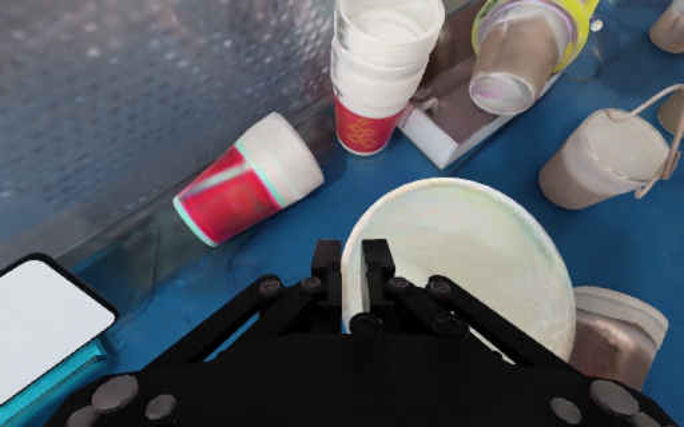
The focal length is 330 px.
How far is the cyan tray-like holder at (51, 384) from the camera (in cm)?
24.1
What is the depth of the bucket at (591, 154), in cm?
28.3
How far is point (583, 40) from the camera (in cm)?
27.7
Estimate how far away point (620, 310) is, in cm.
23.1
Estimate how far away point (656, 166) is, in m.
0.271
